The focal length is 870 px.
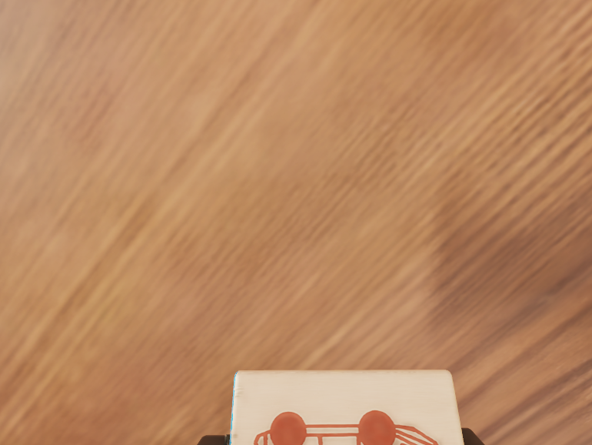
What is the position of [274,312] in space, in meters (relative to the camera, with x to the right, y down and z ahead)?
(-0.004, 0.017, 0.164)

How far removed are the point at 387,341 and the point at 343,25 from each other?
67mm

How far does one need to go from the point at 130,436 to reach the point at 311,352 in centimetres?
4.7

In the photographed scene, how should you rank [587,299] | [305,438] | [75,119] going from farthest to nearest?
1. [587,299]
2. [75,119]
3. [305,438]

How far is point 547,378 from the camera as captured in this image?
6.87 inches

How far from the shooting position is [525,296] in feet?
0.53

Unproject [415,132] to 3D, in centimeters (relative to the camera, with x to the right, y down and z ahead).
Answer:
(1.9, -1.4, 13.9)

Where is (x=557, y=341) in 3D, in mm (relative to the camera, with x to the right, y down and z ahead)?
(50, 23, 168)

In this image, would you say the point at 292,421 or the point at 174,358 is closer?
the point at 292,421

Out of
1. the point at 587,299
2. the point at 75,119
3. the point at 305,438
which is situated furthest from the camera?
the point at 587,299

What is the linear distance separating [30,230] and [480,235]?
78 mm

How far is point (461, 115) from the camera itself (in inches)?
5.39

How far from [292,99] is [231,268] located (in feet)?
0.12

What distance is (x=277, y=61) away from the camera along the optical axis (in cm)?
13.1

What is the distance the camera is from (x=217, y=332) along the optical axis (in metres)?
0.17

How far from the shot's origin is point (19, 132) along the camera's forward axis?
0.457 ft

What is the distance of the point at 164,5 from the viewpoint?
12.6cm

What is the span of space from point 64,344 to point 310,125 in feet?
0.23

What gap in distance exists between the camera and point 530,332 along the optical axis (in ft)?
0.55

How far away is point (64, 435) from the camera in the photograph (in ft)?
0.61

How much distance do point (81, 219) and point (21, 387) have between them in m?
0.05

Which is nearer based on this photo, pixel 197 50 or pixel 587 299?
pixel 197 50
